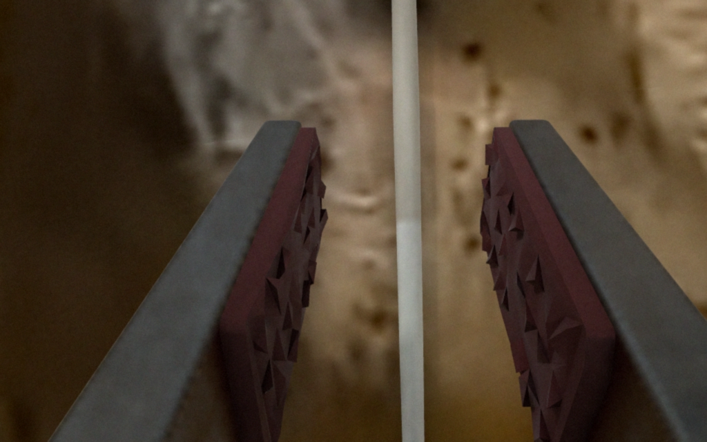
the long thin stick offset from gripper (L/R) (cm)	0.1 right
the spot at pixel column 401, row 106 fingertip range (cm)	2.4
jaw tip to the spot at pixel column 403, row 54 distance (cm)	3.2
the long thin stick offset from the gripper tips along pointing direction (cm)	2.3
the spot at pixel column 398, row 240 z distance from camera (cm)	8.8
